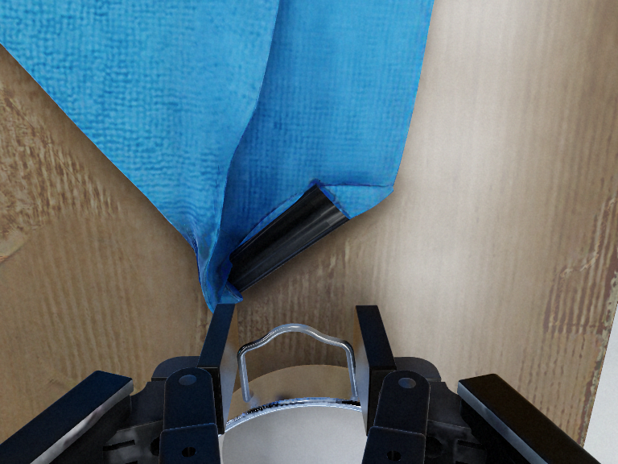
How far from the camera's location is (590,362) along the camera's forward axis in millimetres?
225

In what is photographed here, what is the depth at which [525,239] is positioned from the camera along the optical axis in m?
0.207

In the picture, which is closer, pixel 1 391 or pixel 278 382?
pixel 278 382

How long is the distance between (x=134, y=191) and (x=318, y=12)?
89 millimetres

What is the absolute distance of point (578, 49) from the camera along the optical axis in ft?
0.601

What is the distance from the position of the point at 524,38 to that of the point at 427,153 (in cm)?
4.8

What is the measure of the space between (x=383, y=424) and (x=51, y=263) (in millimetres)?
149

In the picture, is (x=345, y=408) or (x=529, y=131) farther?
(x=529, y=131)

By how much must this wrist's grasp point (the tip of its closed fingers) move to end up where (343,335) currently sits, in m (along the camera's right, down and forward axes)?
(0.017, 0.009, 0.041)

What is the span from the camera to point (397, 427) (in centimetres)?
11.7

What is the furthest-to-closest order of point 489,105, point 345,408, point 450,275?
point 450,275, point 489,105, point 345,408

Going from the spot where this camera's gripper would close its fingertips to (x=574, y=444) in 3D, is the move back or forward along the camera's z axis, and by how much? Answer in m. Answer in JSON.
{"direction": "back", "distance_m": 0.070}

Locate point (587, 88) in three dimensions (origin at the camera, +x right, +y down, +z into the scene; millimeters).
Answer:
(94, -49, 188)

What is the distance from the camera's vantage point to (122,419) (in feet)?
0.409

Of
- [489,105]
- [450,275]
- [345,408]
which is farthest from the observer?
[450,275]

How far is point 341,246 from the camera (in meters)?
0.207

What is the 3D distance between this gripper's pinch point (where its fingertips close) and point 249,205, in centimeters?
4.9

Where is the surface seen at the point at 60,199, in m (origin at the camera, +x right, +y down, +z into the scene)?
(-0.090, -0.012, 0.201)

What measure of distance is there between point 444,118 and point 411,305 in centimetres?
7.3

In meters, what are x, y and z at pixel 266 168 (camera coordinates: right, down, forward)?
(-0.015, -0.022, 0.194)

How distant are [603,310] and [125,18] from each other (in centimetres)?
20.3

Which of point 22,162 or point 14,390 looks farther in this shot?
point 14,390

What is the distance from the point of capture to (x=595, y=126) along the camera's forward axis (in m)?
0.192

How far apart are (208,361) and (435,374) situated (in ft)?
0.192

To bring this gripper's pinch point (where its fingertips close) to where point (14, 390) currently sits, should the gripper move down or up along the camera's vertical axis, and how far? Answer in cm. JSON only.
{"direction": "down", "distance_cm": 3.3}

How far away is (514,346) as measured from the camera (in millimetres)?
223

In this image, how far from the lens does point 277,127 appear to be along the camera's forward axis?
18.8cm
